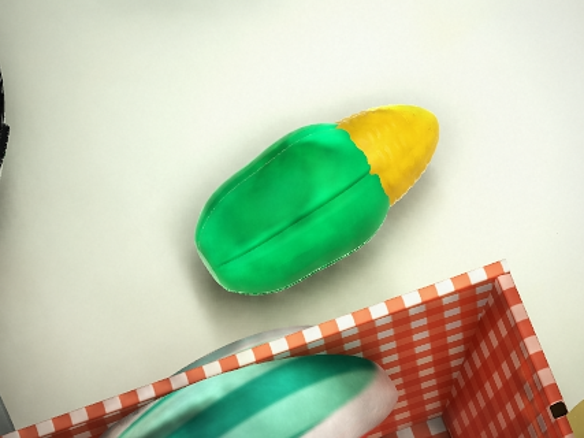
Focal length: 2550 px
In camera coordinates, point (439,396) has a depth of 83.7 centimeters.
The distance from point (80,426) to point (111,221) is 13.0 centimeters.
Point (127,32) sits 88.7 centimeters from the camera.
